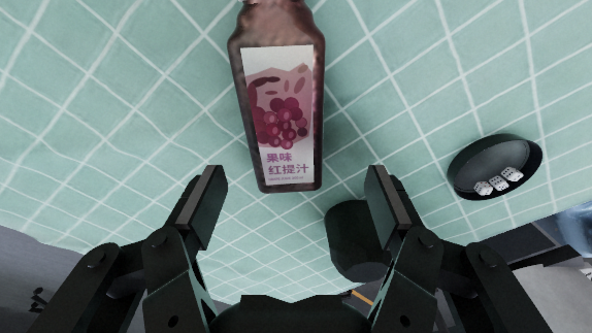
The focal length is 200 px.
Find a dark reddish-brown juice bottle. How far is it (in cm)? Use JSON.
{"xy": [281, 126], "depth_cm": 14.6}
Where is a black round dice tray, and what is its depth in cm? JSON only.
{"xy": [462, 180], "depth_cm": 22.9}
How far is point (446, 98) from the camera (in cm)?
18.1
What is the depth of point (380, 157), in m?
0.21
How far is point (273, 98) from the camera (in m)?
0.13
